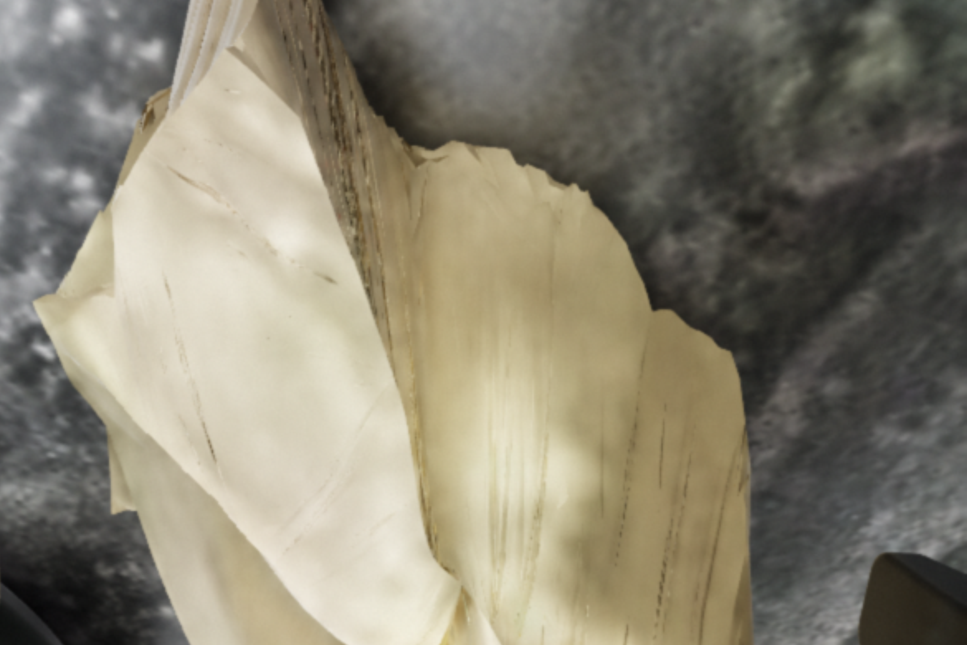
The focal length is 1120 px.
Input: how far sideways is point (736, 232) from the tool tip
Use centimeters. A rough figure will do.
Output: Right: 3 cm
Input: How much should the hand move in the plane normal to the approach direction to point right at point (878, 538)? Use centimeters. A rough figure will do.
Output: Right: 6 cm / down: 2 cm
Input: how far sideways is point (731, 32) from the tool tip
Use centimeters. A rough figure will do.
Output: Right: 3 cm
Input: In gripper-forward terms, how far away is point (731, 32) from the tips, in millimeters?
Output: Approx. 11 mm
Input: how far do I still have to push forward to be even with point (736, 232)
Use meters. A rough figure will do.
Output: Approx. 0.02 m
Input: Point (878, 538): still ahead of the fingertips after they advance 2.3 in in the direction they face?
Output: Nope
